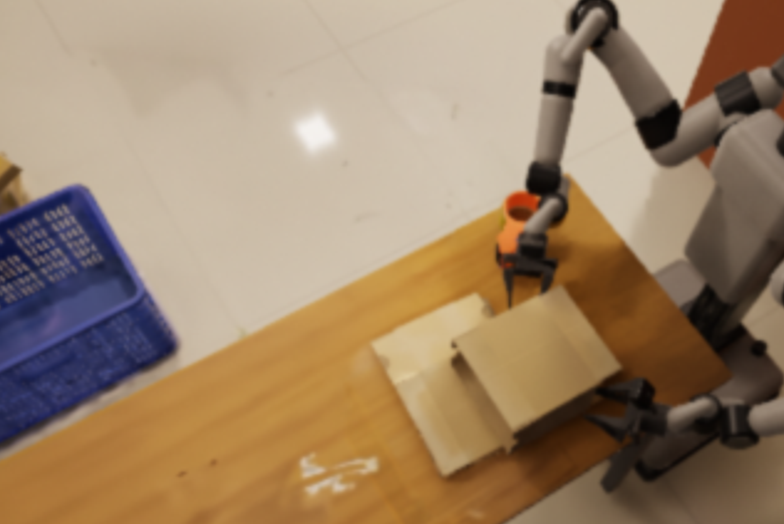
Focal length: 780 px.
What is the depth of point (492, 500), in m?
1.364
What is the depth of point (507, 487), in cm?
137.5
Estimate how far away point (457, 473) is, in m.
1.379
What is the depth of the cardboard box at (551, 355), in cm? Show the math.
True size ≈ 25.0 cm
Endpoints: (474, 400), (595, 331)
Size in the image = √((595 − 474)² + (400 − 331)²) = 139 px
Distance = focal length × true size ÷ size in the image = 780 × 25.0 ÷ 139 = 140.3 cm
